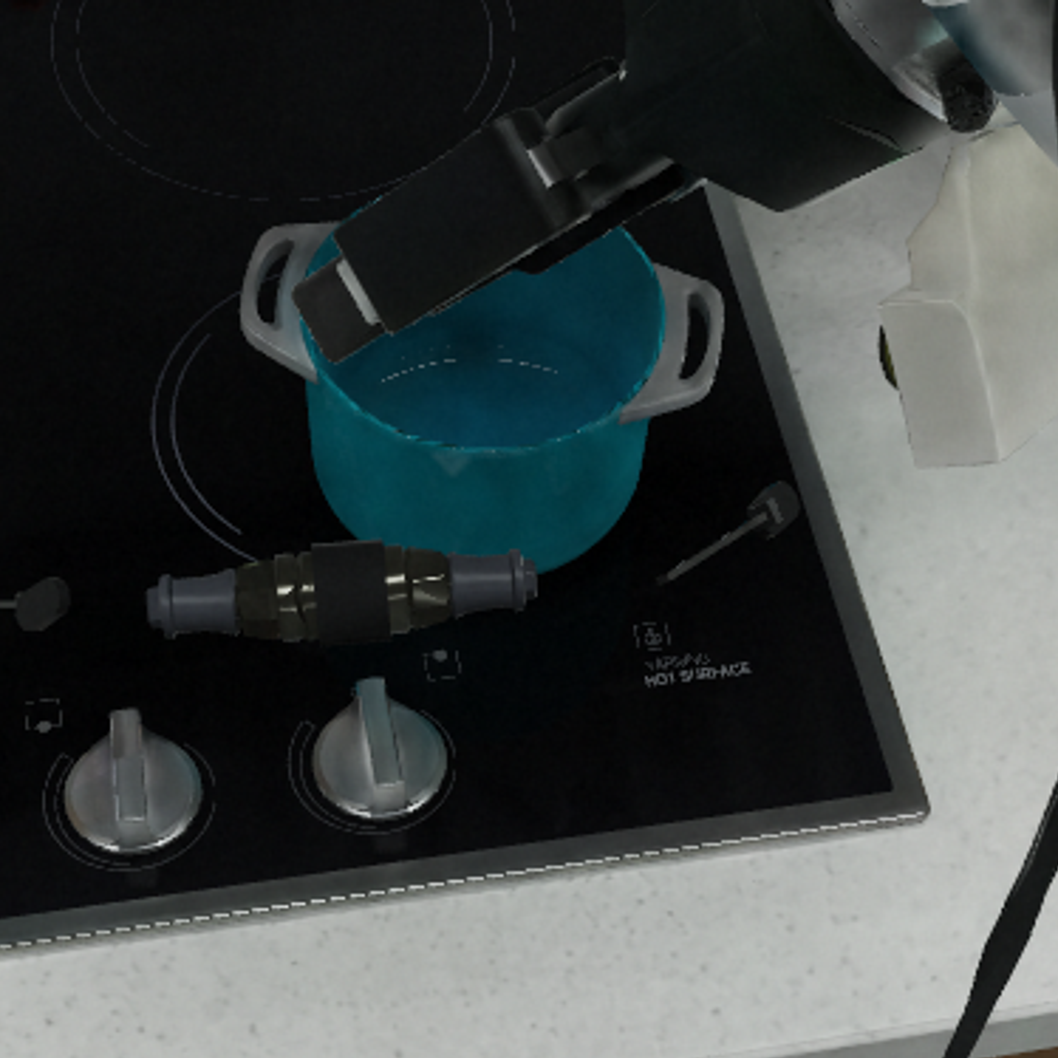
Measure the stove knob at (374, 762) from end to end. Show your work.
Actual span ~ 4.0 cm
Endpoints: (334, 806), (418, 715)
Span in the image = sqrt((418 - 334)**2 + (806 - 715)**2) = 124 px
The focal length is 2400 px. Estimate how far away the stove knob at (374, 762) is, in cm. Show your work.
Depth = focal length * actual span / span in the image = 2400 * 4.0 / 124 = 77.4 cm
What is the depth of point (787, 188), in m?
0.534
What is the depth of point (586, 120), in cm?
53.2
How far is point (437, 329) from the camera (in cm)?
82.1
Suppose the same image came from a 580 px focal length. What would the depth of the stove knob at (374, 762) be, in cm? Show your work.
Depth = focal length * actual span / span in the image = 580 * 4.0 / 124 = 18.7 cm
